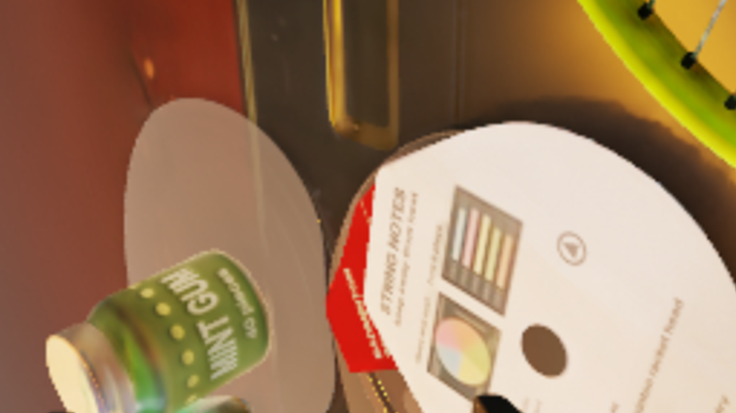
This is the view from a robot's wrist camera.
**Quick check: the gum jar at (x=137, y=362) wider than 2.5cm?**
Yes.

**How much does the gum jar at (x=137, y=362) measure along its longest side?**
It's 8.0cm long.

